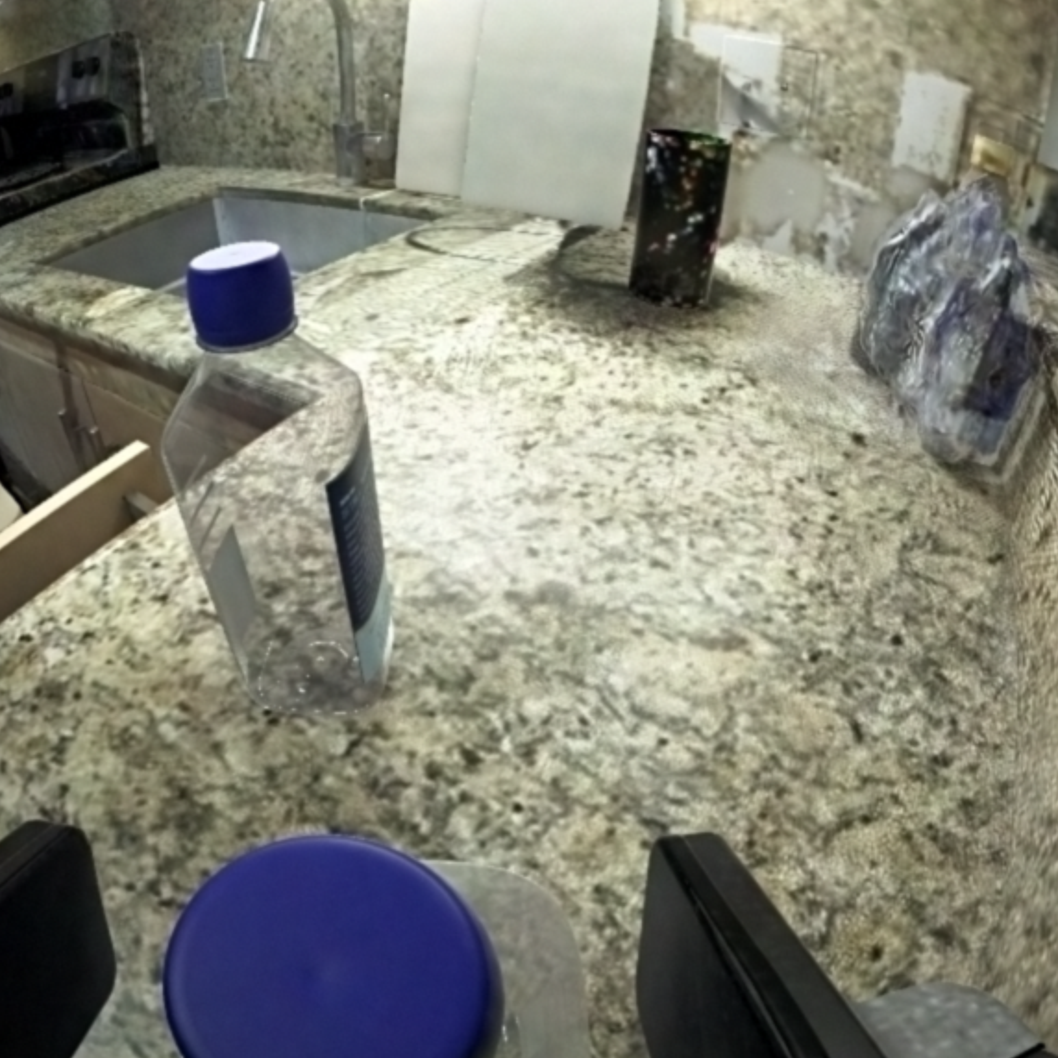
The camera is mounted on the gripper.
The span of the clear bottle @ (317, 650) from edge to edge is 67 mm.
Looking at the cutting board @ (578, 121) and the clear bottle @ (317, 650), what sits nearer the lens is the clear bottle.
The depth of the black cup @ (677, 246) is 545 mm.
